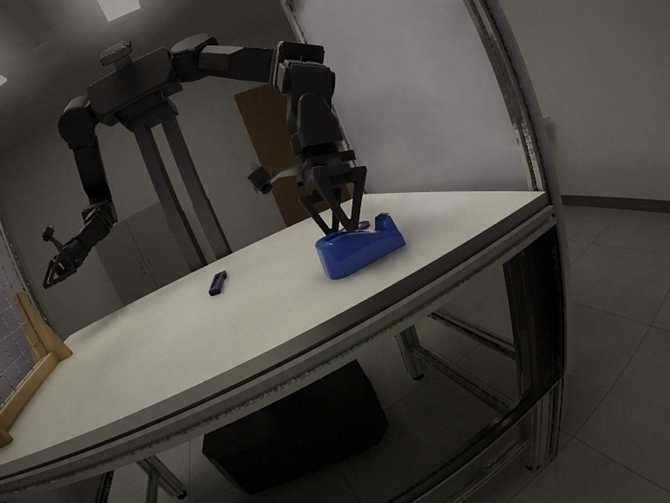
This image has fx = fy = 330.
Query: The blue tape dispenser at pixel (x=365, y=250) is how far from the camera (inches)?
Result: 17.2
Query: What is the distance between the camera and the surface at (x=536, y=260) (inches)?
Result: 18.6
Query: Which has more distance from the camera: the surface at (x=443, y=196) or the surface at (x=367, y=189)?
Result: surface at (x=367, y=189)
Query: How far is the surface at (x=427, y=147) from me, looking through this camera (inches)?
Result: 28.4
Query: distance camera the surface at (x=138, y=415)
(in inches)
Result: 11.0
